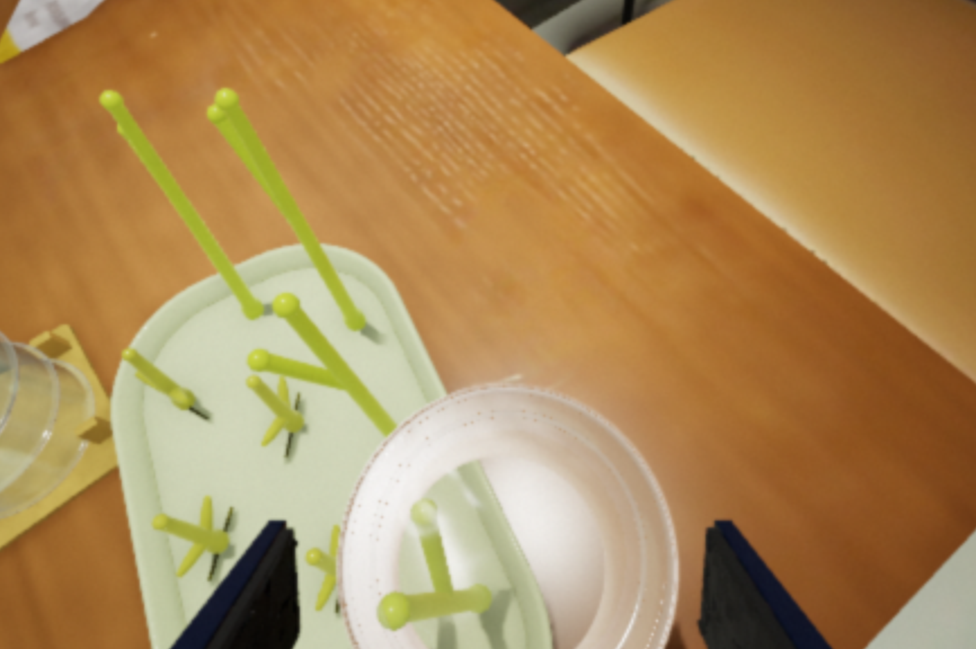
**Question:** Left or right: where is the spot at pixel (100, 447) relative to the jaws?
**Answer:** Left.

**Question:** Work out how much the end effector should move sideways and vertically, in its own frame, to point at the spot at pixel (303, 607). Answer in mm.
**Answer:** 91 millimetres to the left; 110 millimetres down.

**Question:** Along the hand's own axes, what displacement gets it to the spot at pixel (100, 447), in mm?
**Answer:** 230 millimetres to the left; 64 millimetres down; 206 millimetres forward.

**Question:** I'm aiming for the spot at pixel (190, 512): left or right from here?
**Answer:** Left.

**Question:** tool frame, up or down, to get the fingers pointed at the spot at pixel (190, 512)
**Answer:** Down.

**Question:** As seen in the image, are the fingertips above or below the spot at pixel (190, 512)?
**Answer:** Below.

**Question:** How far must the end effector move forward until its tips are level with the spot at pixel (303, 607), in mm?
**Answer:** 132 millimetres.

